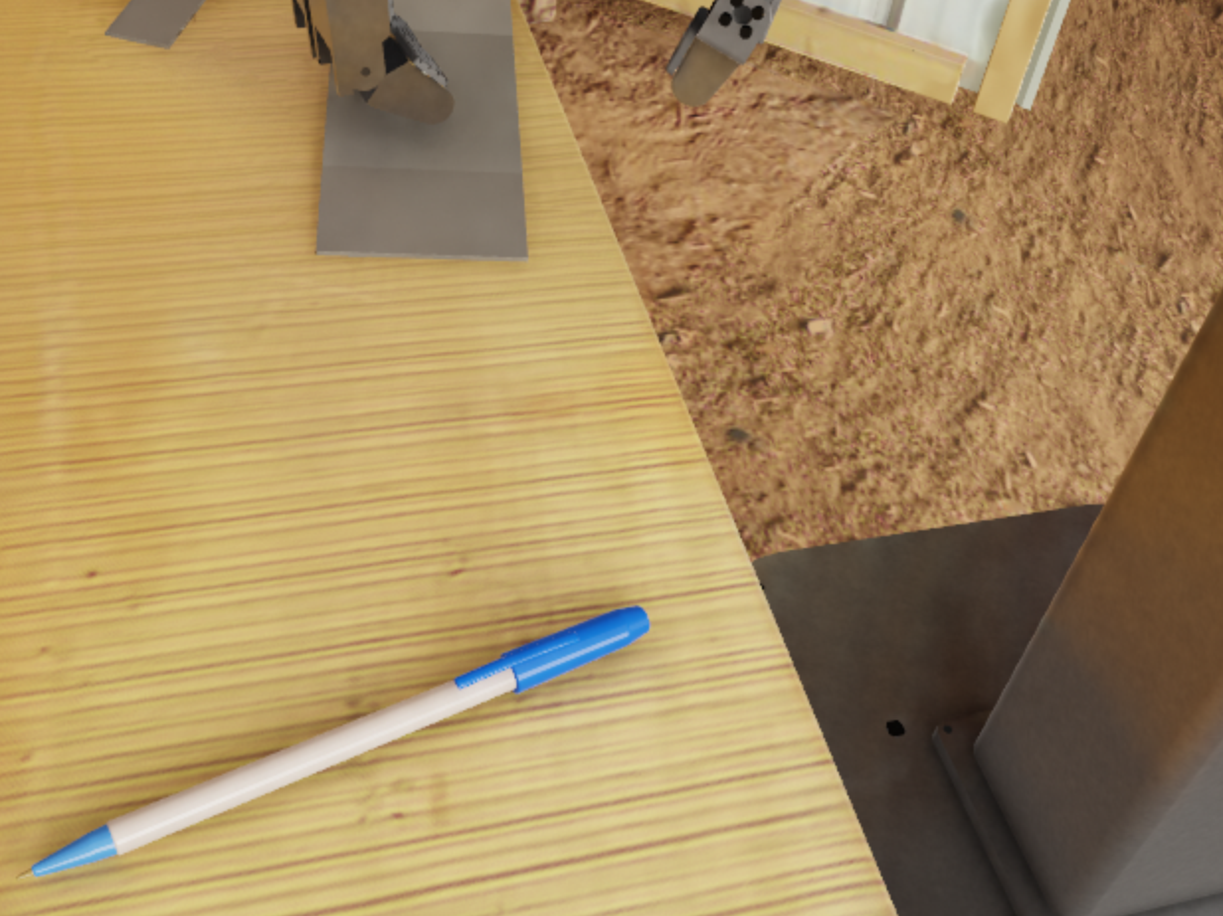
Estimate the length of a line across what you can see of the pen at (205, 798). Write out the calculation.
Physical size ~ 11.1 cm
Endpoints: (15, 879), (512, 670)
Size in pixels = sqrt((512 - 15)**2 + (879 - 670)**2) = 539 px
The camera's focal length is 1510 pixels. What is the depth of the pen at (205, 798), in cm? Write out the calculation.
Distance = focal length * physical size / size in pixels = 1510 * 11.1 / 539 = 31.1 cm
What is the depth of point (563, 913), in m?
0.315
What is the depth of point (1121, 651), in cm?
83.5
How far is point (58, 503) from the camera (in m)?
0.373
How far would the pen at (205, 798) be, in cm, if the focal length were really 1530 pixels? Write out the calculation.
Distance = focal length * physical size / size in pixels = 1530 * 11.1 / 539 = 31.5 cm
